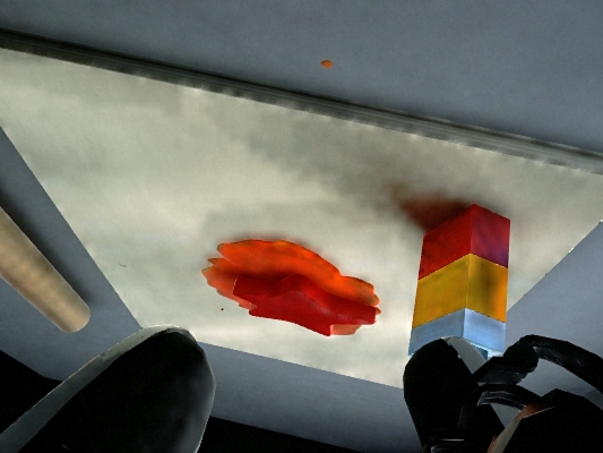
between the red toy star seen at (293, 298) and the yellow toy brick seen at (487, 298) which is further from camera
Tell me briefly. The red toy star, I'd say.
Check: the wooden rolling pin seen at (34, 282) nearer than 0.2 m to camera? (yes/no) no
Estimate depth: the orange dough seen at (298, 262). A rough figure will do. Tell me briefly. Approximately 0.26 m.
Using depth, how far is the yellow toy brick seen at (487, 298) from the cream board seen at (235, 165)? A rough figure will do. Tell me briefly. Around 0.10 m.
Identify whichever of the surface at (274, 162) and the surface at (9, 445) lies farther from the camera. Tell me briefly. The surface at (274, 162) is deeper.
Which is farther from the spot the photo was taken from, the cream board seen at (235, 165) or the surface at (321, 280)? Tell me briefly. The surface at (321, 280) sits farther back.
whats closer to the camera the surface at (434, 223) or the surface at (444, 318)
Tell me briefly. The surface at (444, 318).
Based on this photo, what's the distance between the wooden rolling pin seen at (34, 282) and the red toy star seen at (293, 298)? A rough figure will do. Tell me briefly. Just about 0.18 m.
